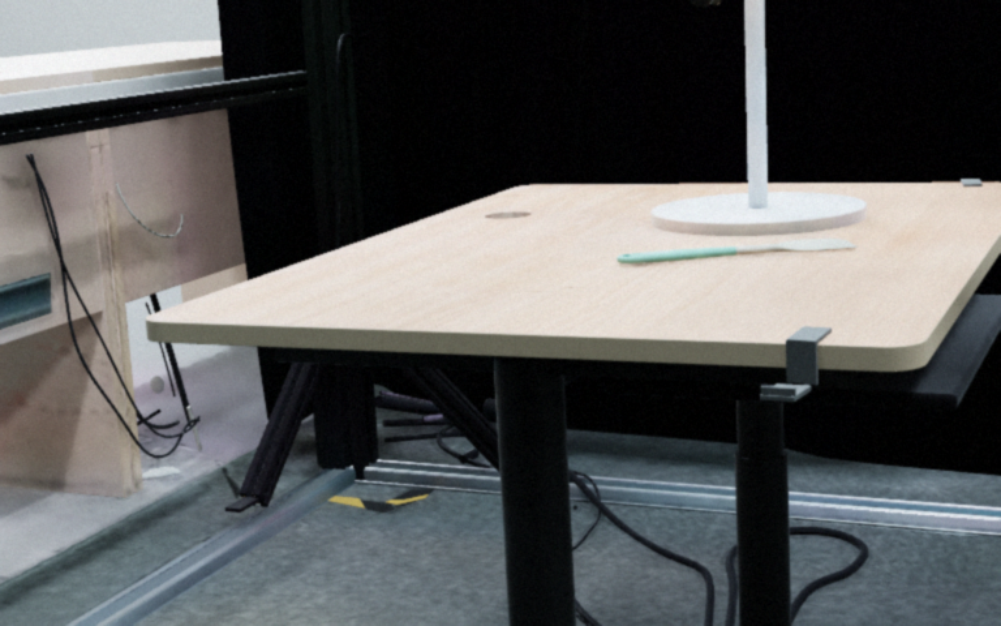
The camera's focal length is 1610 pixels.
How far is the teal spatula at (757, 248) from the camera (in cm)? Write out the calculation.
True size ~ 20.7 cm
Endpoints: (616, 258), (850, 242)
Size in pixels = sqrt((850 - 616)**2 + (258 - 242)**2) = 235 px
Distance = focal length * true size / size in pixels = 1610 * 20.7 / 235 = 141.8 cm
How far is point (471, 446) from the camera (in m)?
3.00
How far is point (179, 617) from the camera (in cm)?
224.5
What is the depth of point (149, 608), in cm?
225.5
